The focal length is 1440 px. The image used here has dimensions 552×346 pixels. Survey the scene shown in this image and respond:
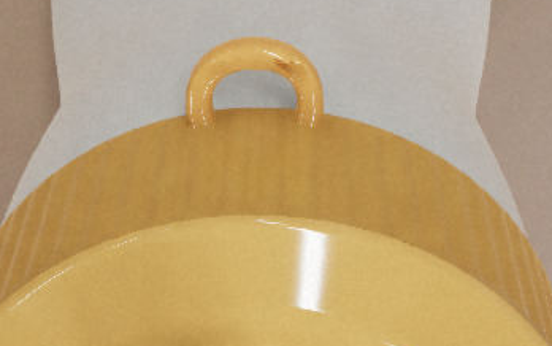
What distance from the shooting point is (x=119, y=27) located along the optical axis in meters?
0.148

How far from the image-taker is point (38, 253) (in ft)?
0.338

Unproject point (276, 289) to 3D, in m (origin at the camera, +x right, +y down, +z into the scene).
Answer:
(0.000, 0.008, 0.097)

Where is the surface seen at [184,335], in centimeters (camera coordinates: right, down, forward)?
(-0.6, 1.1, 9.8)

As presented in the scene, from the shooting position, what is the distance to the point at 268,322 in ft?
0.319

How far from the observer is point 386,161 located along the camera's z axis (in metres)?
0.109

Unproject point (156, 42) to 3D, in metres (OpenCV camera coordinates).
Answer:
(-0.011, -0.012, 0.133)

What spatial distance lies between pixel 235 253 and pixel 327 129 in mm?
17

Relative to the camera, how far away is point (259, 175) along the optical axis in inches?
4.04

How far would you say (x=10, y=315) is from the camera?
0.329 feet

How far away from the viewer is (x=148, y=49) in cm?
13.2

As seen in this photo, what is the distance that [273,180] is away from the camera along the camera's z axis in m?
0.102

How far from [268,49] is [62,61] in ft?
0.230

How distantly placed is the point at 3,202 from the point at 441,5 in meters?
0.134

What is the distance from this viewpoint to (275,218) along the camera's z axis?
97mm
